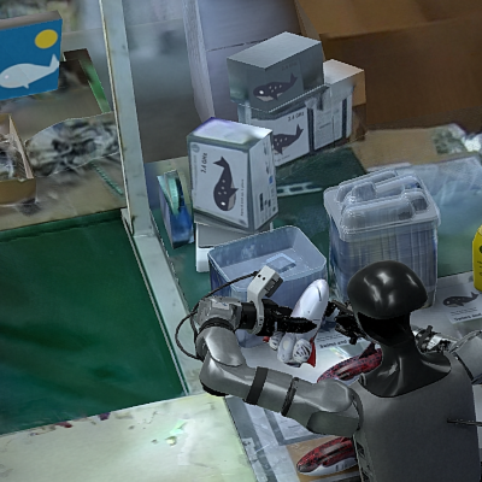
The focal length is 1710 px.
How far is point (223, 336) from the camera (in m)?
2.843
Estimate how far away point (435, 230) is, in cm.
346.2
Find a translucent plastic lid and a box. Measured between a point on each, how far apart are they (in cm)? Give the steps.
Translucent plastic lid: at (358, 204), depth ≈ 341.7 cm
Box: at (242, 164), depth ≈ 362.0 cm
Gap in the image plane ≈ 26.3 cm
Depth gap = 362.0 − 341.7 = 20.3 cm
Straight-line distance = √(gap in the image plane² + depth gap²) = √(26.3² + 20.3²) = 33.2 cm
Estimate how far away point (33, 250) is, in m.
3.836
